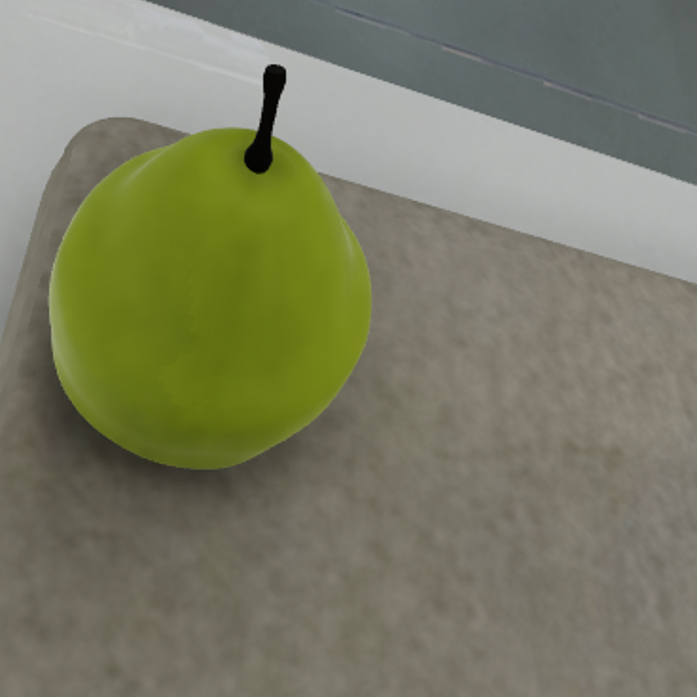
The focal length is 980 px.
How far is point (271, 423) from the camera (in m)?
0.195
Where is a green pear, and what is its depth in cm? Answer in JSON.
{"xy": [180, 286], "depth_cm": 18.2}
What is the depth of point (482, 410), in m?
0.267
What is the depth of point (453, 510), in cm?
24.9
